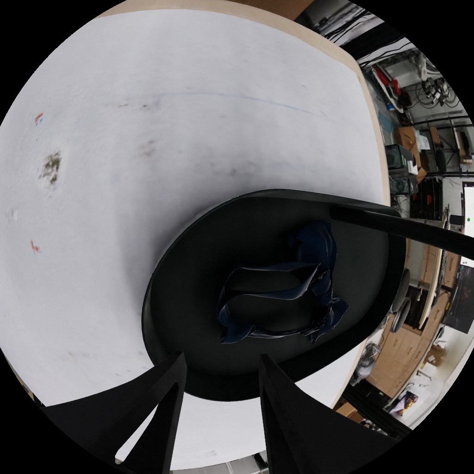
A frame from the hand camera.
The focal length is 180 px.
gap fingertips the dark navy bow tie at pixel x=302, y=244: 87 millimetres
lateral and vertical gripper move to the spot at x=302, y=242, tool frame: 51 millimetres right; 48 millimetres up
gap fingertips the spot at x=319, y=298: 90 millimetres
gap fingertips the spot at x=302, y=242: 88 millimetres
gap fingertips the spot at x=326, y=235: 111 millimetres
